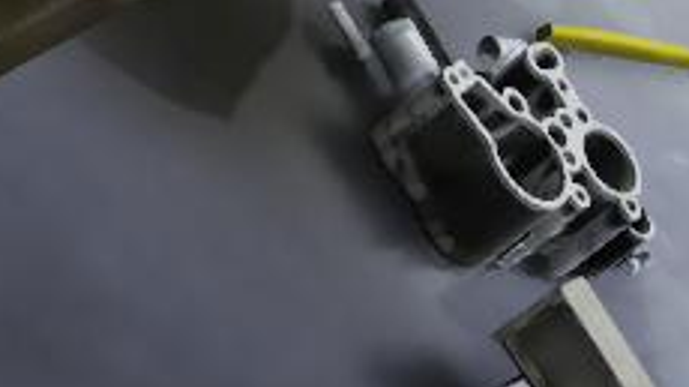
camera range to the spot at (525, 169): 94.4 cm
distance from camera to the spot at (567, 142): 94.2 cm
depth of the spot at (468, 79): 92.5 cm
